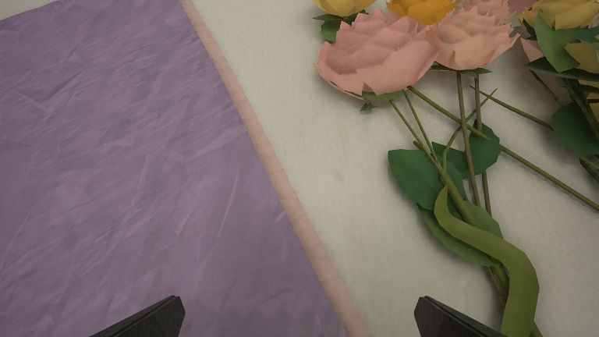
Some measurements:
L/R offset to the flower spray located at (573, 83) from the tips?
Something like 0.193 meters to the right.
Please estimate the fingertips' distance from point (331, 61).
Around 0.172 meters, I'd say.
Please report the left/right offset of point (501, 112) from the gripper.
It comes to 0.154 meters to the right.
Is point (241, 102) found on the right side of the jaws from the camera's view?
no
Quick one: depth of the flower spray located at (573, 83)?
Its depth is about 0.212 meters.
